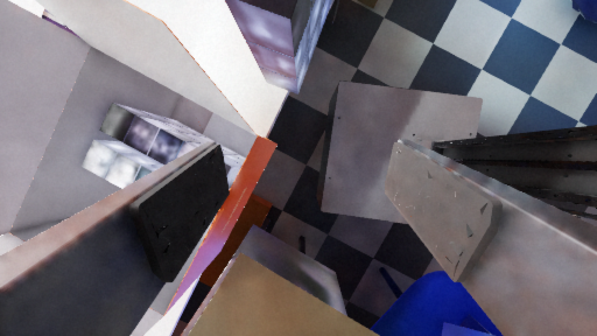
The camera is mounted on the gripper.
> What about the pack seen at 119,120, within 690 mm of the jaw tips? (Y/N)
Y.
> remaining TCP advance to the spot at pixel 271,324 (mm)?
79 mm.
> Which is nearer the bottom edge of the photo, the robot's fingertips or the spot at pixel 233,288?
The spot at pixel 233,288.
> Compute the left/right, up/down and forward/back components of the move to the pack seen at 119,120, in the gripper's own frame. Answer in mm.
252 mm left, then 13 mm down, then 187 mm forward.
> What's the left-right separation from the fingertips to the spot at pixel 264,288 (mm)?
57 mm left.
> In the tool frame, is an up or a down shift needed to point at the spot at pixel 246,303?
Down.
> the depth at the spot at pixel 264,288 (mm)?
289 mm.
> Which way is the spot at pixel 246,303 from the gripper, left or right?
Left.
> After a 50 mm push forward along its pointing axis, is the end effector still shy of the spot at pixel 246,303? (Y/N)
Y.
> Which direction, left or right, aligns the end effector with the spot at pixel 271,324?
Left.
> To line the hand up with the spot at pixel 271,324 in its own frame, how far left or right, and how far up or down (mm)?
43 mm left, then 280 mm down.
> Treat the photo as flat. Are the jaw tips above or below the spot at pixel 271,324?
Above.
